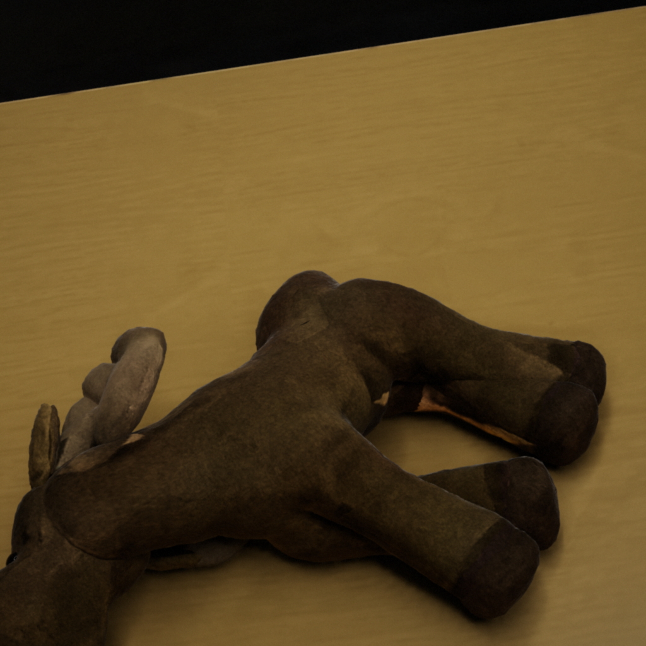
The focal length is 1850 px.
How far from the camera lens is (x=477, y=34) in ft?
2.731

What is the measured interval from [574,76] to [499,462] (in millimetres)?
247

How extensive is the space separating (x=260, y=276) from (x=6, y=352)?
0.104 m

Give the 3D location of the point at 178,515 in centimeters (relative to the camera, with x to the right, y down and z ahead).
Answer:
(-4.6, 6.2, 59.4)

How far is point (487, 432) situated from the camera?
0.648 m

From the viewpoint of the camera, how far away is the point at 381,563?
2.049 feet

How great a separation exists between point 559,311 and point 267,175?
0.149 meters

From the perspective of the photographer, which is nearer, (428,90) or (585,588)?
(585,588)

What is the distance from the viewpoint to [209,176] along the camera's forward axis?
783 mm

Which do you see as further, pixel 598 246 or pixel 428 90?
pixel 428 90

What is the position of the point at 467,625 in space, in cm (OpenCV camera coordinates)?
(4.7, 9.8, 60.2)

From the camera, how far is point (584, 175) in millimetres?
755

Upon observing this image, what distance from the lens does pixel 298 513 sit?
0.603m

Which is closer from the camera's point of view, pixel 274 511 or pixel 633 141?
pixel 274 511

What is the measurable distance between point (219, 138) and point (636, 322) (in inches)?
8.30

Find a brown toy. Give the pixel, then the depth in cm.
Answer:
[295,449], 58.9 cm

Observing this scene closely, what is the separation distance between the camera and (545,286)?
2.333 ft

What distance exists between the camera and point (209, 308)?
2.378 ft
